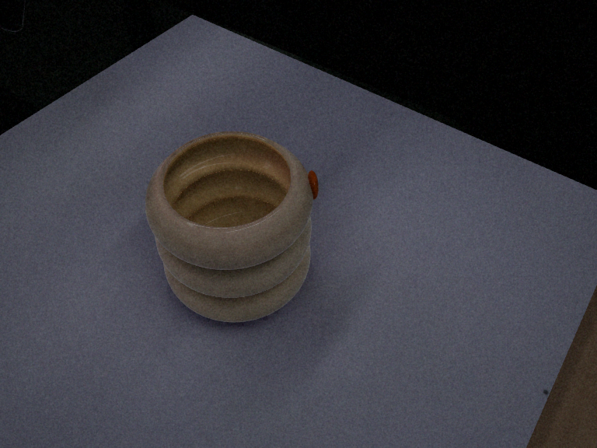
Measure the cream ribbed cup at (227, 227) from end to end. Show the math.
Actual size: about 12.7 cm
Endpoints: (216, 320), (239, 131)
Size in pixels = sqrt((239 - 216)^2 + (320 - 131)^2) = 190 px
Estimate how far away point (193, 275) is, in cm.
33.3
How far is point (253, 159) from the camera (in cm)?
38.0
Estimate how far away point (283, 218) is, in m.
0.316
